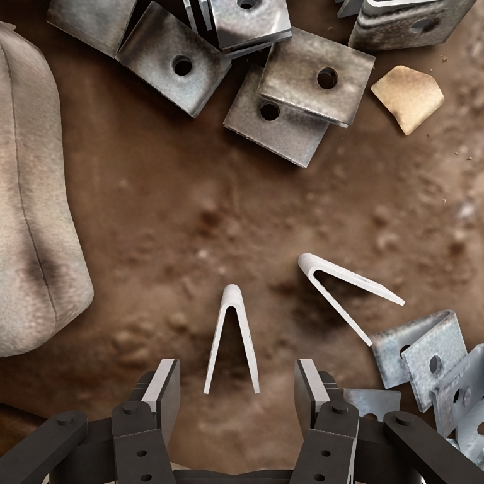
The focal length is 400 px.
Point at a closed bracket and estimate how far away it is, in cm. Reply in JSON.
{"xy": [244, 113], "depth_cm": 17.5}
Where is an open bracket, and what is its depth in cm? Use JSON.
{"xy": [439, 353], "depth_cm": 18.3}
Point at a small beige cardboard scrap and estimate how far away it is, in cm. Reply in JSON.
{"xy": [409, 107], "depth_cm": 18.1}
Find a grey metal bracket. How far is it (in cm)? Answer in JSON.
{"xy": [230, 292], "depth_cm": 18.0}
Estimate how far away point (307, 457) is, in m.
0.097
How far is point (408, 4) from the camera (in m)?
0.150
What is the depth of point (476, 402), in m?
0.198
